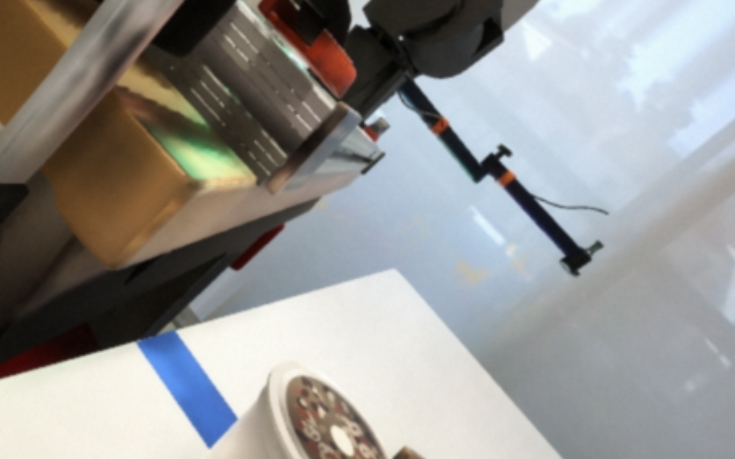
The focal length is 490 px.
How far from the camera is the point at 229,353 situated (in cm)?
19.7

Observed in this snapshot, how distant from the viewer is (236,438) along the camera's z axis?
0.113m

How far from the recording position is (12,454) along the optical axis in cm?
9.5

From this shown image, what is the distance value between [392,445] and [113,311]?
10.63 inches

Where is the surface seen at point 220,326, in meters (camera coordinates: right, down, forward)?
(-0.066, 0.043, 0.207)

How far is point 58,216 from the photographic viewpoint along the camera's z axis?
4.61 inches

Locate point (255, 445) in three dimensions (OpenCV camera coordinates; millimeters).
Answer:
(-26, 49, 106)

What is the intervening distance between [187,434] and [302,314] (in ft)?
0.508

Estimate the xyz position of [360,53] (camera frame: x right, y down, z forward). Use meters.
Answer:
(-0.009, -0.136, 0.396)

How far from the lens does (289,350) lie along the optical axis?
24.6cm

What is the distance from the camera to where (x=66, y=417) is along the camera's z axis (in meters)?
0.112

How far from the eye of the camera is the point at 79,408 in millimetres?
118

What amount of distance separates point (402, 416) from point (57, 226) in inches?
9.78

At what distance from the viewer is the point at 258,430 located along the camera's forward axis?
0.354 ft

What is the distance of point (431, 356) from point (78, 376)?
1.368ft

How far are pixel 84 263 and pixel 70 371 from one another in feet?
0.104

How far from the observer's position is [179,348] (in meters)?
0.171
